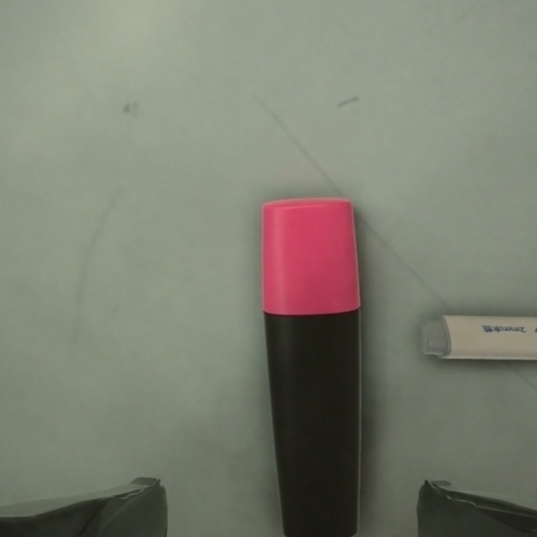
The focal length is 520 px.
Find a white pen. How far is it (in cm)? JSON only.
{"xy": [515, 340], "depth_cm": 15.0}
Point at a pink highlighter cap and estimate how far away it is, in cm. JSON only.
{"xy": [290, 239], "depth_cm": 14.1}
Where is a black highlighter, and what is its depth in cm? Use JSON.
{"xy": [307, 459], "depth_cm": 15.4}
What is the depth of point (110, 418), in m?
0.168
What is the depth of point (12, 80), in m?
0.151
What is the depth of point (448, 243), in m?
0.157
